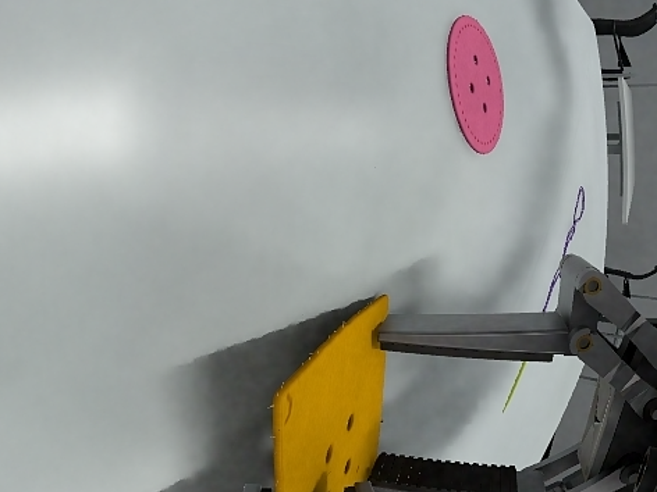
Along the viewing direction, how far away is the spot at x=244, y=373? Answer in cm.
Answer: The spot at x=244, y=373 sits about 12.2 centimetres away.
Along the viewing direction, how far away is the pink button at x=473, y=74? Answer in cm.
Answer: The pink button at x=473, y=74 sits about 21.4 centimetres away.
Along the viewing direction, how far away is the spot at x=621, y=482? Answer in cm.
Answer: The spot at x=621, y=482 sits about 12.0 centimetres away.
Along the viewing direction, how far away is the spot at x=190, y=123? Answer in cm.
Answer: The spot at x=190, y=123 sits about 10.0 centimetres away.
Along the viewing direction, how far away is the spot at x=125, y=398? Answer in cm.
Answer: The spot at x=125, y=398 sits about 9.4 centimetres away.
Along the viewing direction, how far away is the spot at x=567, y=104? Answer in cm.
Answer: The spot at x=567, y=104 sits about 43.2 centimetres away.
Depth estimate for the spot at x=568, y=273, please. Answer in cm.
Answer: I'd say 13.3 centimetres.
